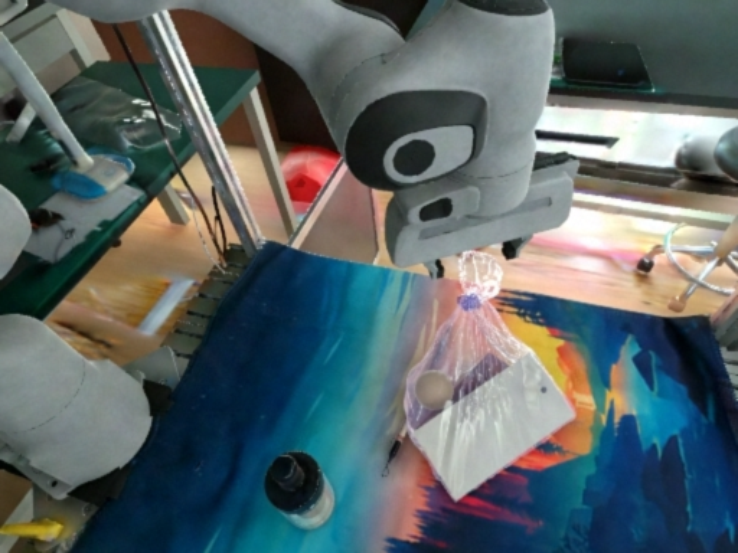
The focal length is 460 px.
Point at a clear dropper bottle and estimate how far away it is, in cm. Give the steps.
Location: (327, 493)
Edges: (294, 524), (332, 491)
Apparent span = √((332 − 294)² + (524 − 491)²) = 50 px
Actual span ≈ 5.8 cm
Distance from the camera = focal length × actual span / apparent span = 460 × 5.8 / 50 = 53.4 cm
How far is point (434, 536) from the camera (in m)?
0.565
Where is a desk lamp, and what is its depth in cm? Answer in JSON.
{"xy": [111, 167], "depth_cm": 108.8}
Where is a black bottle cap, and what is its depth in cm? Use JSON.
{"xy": [287, 477], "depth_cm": 47.9}
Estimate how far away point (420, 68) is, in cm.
31.9
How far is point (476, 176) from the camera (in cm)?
39.7
